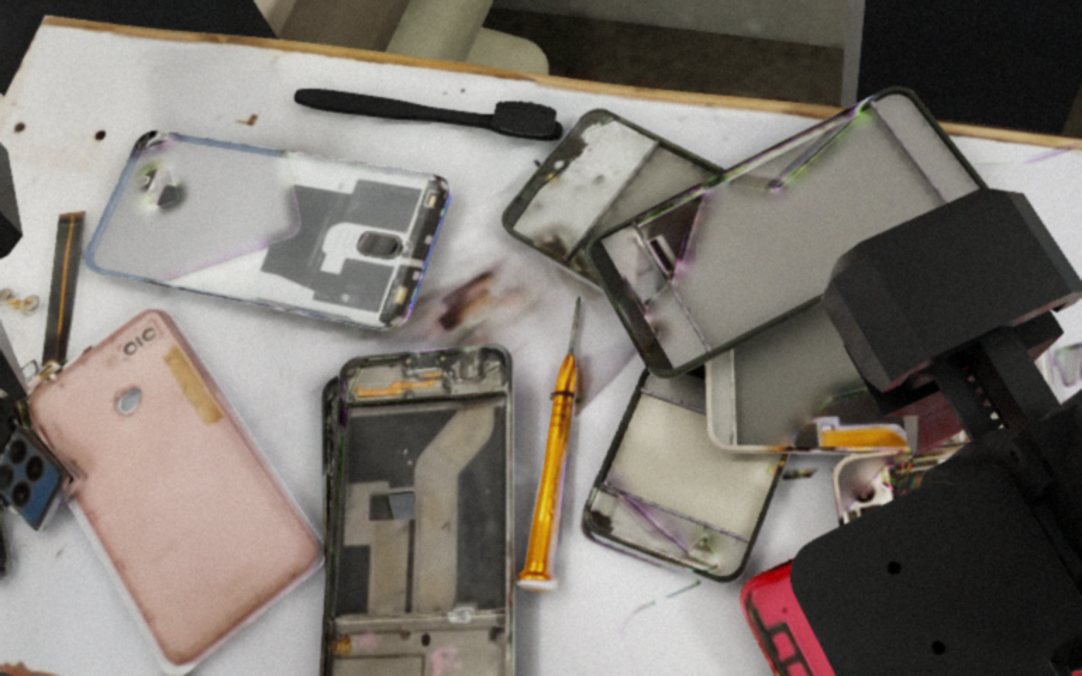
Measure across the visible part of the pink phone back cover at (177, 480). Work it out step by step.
Real span ≈ 8.3 cm
Edges: (87, 540), (250, 433)
Span in pixels = √((250 - 87)² + (540 - 433)²) = 195 px
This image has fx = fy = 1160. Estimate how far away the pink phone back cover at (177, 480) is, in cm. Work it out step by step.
Depth = focal length × real span / span in pixels = 1160 × 8.3 / 195 = 49.4 cm
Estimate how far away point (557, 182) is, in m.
0.524
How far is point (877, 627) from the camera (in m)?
0.272
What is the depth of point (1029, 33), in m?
0.709
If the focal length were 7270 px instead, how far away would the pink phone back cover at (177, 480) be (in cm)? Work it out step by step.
Depth = focal length × real span / span in pixels = 7270 × 8.3 / 195 = 309.4 cm
